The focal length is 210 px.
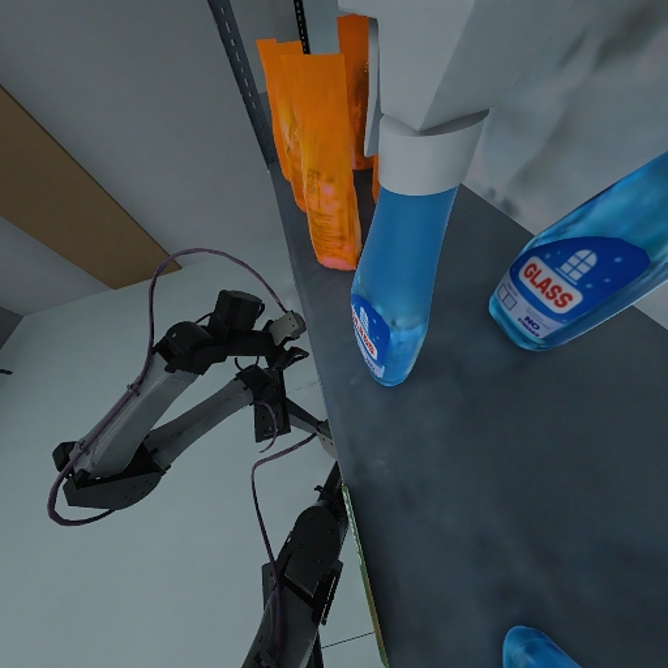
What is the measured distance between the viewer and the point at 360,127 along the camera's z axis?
1.487 feet

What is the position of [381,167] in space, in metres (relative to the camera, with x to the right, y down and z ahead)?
(0.016, -0.058, 0.071)

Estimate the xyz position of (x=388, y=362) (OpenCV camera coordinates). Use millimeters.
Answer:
(44, 23, 166)

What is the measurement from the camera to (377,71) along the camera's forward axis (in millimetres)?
72

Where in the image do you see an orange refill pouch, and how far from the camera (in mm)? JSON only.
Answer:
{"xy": [337, 202], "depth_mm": 251}

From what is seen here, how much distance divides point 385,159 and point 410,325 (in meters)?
0.082

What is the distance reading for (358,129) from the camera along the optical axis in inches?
18.05

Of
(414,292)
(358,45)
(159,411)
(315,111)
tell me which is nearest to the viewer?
(414,292)

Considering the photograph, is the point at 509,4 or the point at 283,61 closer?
the point at 509,4

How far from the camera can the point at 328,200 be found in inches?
9.94

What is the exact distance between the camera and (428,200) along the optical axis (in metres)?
0.071

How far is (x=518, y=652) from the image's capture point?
0.398 feet

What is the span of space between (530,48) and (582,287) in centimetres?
18.8

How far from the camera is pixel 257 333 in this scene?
43.2cm

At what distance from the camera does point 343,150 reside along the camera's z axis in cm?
20.7

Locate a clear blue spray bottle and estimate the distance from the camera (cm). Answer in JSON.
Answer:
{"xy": [393, 282], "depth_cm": 10.5}

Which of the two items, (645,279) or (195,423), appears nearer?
(645,279)

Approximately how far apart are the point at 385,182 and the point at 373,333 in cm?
9.5

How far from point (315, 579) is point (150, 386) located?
0.321 m
